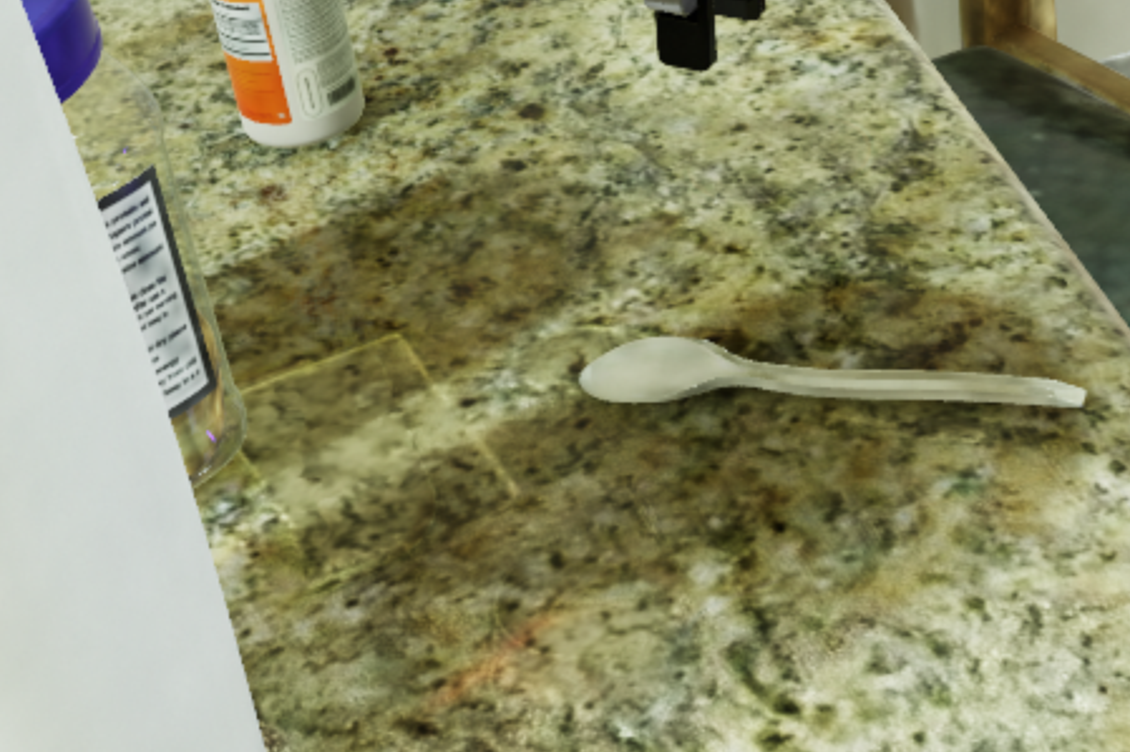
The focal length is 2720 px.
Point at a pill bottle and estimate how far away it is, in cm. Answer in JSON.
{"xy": [315, 101], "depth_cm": 106.8}
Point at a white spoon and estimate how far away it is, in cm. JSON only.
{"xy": [688, 360], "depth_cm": 89.6}
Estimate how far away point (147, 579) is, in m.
0.687
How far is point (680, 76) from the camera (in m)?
1.082
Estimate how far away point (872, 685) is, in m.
0.770
